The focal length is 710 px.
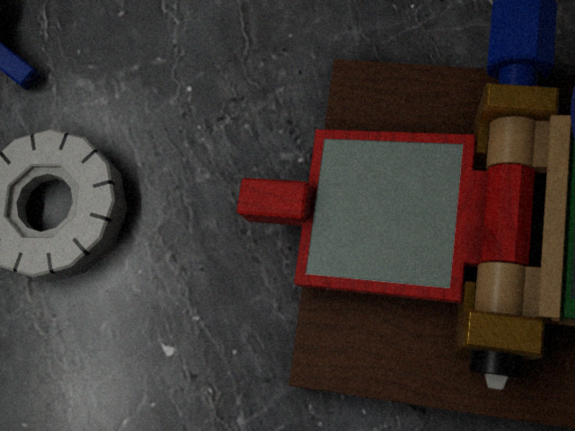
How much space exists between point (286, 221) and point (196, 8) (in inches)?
4.79

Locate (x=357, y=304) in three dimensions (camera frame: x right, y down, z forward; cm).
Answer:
(2.6, 3.3, 26.7)

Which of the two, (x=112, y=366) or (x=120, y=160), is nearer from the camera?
(x=112, y=366)

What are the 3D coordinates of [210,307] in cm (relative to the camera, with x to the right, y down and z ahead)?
(-3.1, 3.8, 29.1)

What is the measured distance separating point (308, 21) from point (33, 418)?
0.205 m

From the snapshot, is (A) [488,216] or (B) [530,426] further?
(B) [530,426]

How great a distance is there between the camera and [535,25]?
0.247 metres

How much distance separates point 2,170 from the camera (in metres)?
0.302

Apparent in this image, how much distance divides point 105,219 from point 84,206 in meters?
0.011

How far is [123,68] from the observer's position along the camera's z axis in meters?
0.324

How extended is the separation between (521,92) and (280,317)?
0.124 meters

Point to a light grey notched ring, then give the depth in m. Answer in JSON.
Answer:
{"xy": [4, 232], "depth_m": 0.294}

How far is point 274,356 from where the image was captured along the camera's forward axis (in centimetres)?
28.2

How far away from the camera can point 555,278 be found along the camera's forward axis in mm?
223

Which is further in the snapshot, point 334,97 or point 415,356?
point 334,97

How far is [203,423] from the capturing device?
28.0cm

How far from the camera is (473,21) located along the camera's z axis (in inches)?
12.02

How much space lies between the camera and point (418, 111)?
28.2cm
